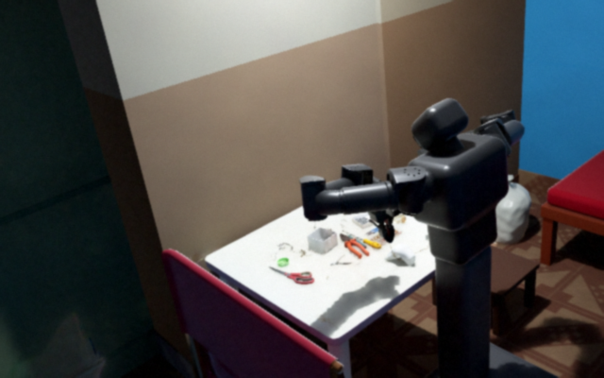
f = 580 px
The image puts the open square box at pixel (332, 240) at a depth of 8 feet.
The spot at (100, 291) lies at roughly 9 feet from the camera.
By my estimate, the orange pliers at pixel (352, 242) are 8 feet from the camera.
The estimated distance from the white cushion at pixel (398, 252) to the open square box at pixel (332, 240) is 1 foot.
The 3D distance between the red scissors at pixel (299, 277) and the orange pliers at pixel (352, 242) comes to 1 foot.
The white cushion at pixel (398, 252) is at a depth of 7 feet.
Relative to the camera, the spot at (261, 100) sits at a depth of 8 feet.
The range from the camera to the red scissors at pixel (299, 277) is 8 feet.
